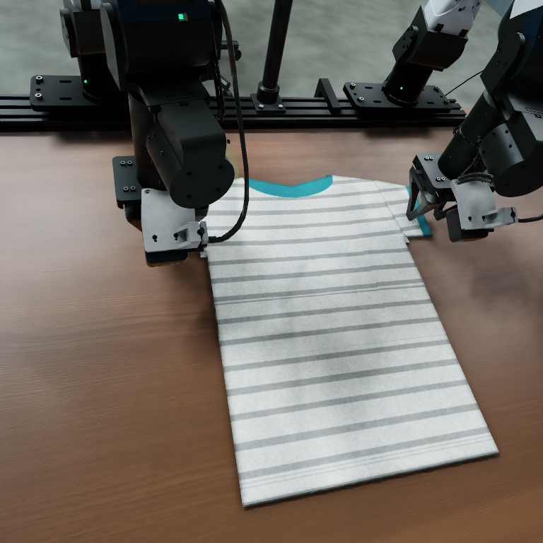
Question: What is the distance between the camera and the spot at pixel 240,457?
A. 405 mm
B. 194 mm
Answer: A.

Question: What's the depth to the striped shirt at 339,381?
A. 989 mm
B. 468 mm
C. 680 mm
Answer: B.

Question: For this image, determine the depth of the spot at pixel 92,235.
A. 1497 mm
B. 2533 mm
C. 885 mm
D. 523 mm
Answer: D.

